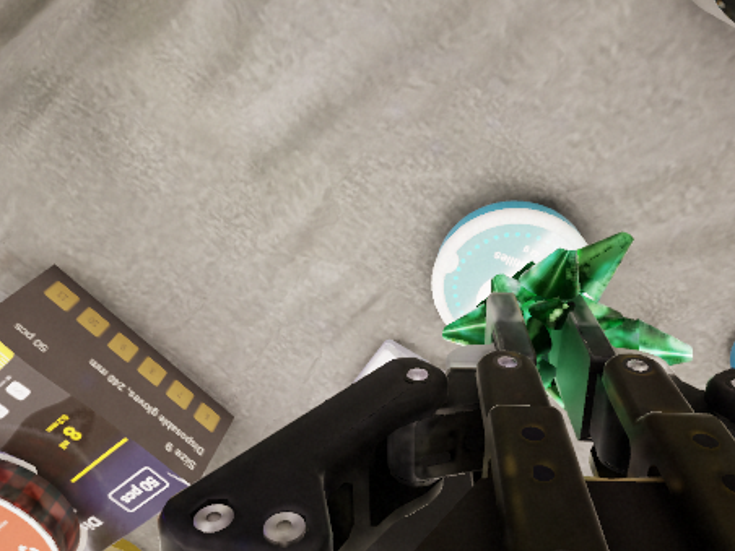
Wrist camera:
Question: Which would the camera see as farther away: the point at (408, 99) or the point at (150, 299)?
Answer: point at (150, 299)

Question: From where the camera sits, does the point at (251, 342) lie nearer than the point at (213, 101)? Yes or no?
Answer: no

Question: Does the black glove box @ (44, 363) sit beyond the 20 cm mark from the camera? Yes or no?
Answer: yes

